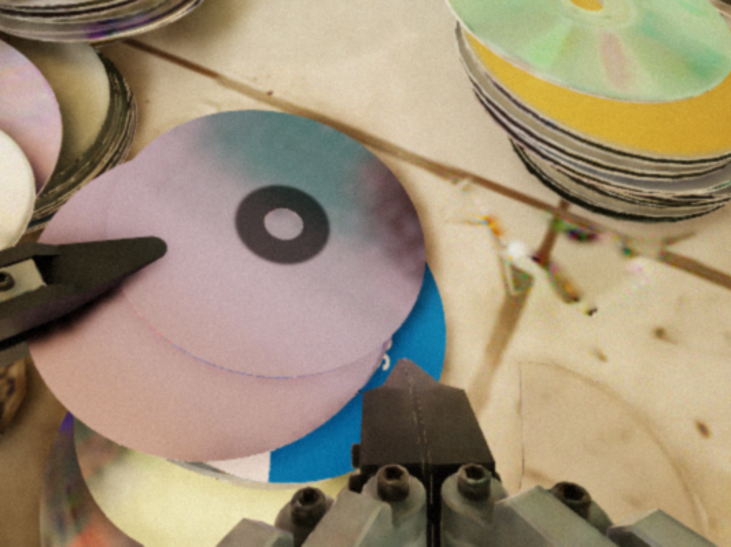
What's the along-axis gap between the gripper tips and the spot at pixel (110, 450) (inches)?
Roughly 0.4 in
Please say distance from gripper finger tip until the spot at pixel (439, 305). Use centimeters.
Roughly 4.7 cm
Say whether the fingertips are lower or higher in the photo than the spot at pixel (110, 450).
Higher
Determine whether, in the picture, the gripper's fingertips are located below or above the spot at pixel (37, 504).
Above
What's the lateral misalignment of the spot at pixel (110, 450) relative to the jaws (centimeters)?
10.8 cm left
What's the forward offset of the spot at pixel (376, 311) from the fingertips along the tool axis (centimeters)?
Roughly 2.5 cm
